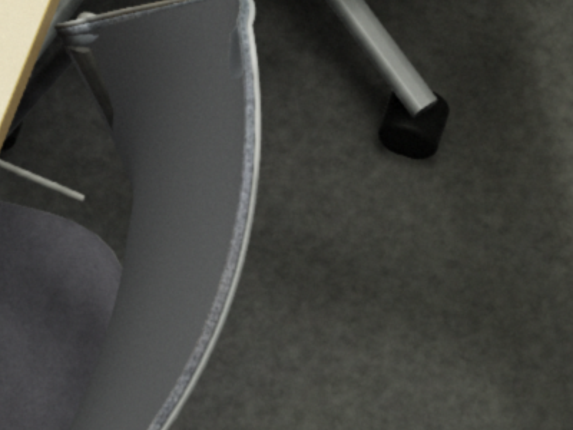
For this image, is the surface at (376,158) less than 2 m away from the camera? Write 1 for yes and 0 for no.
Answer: 0
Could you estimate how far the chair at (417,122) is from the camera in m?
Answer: Estimated at 3.60 m.
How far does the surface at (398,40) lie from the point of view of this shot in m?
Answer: The camera is 3.69 m from the surface at (398,40).
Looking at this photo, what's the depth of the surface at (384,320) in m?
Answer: It's about 3.56 m away.
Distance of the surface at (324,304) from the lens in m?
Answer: About 3.56 m from the camera.
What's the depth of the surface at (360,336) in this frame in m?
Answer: Around 3.55 m.
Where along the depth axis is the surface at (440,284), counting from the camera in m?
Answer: Estimated at 3.58 m.
